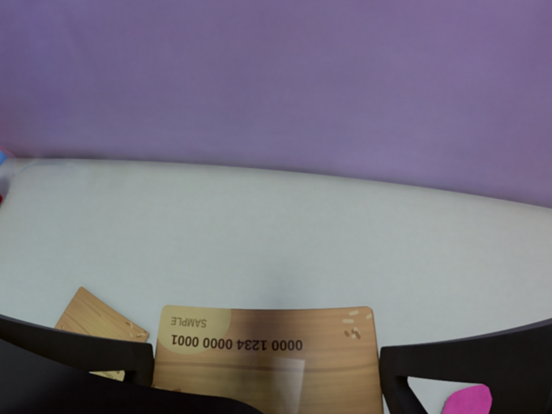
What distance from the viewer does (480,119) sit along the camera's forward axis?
178 millimetres

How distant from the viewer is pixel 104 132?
25.9cm

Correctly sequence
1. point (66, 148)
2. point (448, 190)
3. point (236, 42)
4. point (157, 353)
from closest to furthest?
point (157, 353)
point (236, 42)
point (448, 190)
point (66, 148)

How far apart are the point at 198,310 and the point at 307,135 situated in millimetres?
174

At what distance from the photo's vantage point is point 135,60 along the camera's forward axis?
0.177m

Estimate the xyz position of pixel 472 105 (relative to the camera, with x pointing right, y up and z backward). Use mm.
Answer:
(149, 77, -170)

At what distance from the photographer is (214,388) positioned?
8.7 centimetres

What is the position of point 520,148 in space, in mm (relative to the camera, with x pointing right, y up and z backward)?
(225, 55, -190)

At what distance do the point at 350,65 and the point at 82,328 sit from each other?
284 millimetres

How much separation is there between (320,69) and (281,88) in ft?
0.109

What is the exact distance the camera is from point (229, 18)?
148 mm

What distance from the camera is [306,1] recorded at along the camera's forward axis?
0.133 meters

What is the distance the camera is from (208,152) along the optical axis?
28.8cm

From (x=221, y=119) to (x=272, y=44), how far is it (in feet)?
0.279

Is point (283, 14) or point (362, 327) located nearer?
point (362, 327)

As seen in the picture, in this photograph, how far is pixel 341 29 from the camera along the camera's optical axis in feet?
0.478

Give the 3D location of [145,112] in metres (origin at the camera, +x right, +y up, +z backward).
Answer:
(-0.117, 0.085, -0.227)

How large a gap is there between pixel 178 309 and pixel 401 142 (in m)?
0.210

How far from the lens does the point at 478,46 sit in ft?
0.423

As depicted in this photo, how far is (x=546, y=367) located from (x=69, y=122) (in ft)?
1.195

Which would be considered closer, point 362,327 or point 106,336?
point 362,327

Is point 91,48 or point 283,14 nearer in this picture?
point 283,14

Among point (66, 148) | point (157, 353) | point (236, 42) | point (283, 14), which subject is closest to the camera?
point (157, 353)
